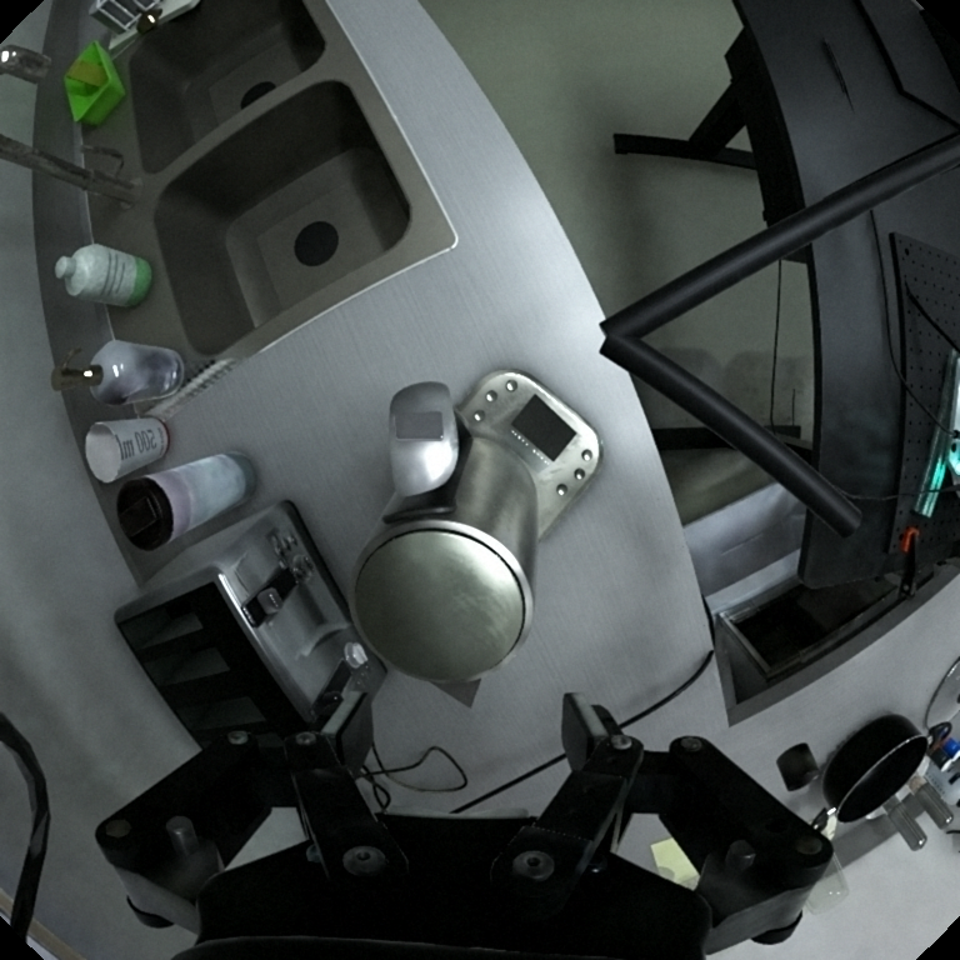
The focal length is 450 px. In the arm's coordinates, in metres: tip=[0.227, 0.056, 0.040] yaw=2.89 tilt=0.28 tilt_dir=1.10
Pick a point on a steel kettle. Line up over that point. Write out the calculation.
Steel kettle: at (458, 535)
Where the gripper would land: (482, 591)
Offset right in the picture ≈ -0.014 m
Offset up in the picture ≈ 0.031 m
Picture right, in the arm's axes = (cos(yaw), sin(yaw)) = (cos(2.89), sin(2.89)) = (-0.969, 0.249)
Picture up, in the arm's axes = (-sin(yaw), cos(yaw)) = (-0.249, -0.969)
Move = offset right × picture right + offset up × picture up = -0.014 × (-0.969, 0.249) + 0.031 × (-0.249, -0.969) = (0.006, -0.034) m
Target = tip + move = (0.227, 0.056) + (0.006, -0.034) = (0.233, 0.022) m
Length of the move = √(0.006² + (-0.034)²) = 0.035 m
Already lined up (within 0.02 m)? 0.035 ≥ 0.02, so no
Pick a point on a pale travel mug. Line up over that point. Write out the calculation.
Pale travel mug: at (190, 495)
Where the gripper would land: (482, 591)
Offset right in the picture ≈ -0.294 m
Offset up in the picture ≈ 0.019 m
Picture right, in the arm's axes = (cos(yaw), sin(yaw)) = (cos(2.89), sin(2.89)) = (-0.969, 0.249)
Picture up, in the arm's axes = (-sin(yaw), cos(yaw)) = (-0.249, -0.969)
Move = offset right × picture right + offset up × picture up = -0.294 × (-0.969, 0.249) + 0.019 × (-0.249, -0.969) = (0.280, -0.092) m
Target = tip + move = (0.227, 0.056) + (0.280, -0.092) = (0.507, -0.036) m
Length of the move = √(0.280² + (-0.092)²) = 0.295 m
Already lined up (within 0.02 m)? 0.295 ≥ 0.02, so no
